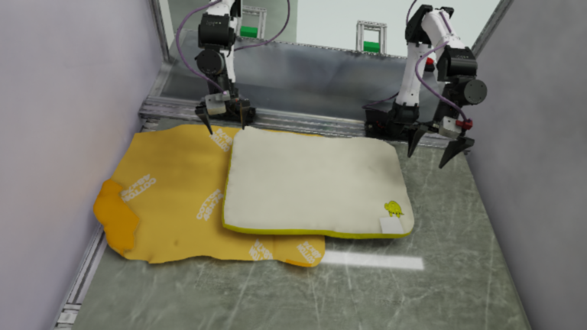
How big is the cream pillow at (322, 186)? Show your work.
Actual size ≈ 52.0 cm
Edge pixels: (227, 177), (407, 195)
Apparent size = √((407 − 227)² + (195 − 177)²) = 181 px
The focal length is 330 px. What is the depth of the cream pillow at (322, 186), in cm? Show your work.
Depth = focal length × actual size ÷ apparent size = 330 × 52.0 ÷ 181 = 94.8 cm
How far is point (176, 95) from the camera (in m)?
1.22
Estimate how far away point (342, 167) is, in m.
0.97
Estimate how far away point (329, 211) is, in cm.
90.0
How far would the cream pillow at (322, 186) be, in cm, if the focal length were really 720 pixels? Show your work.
Depth = focal length × actual size ÷ apparent size = 720 × 52.0 ÷ 181 = 206.9 cm
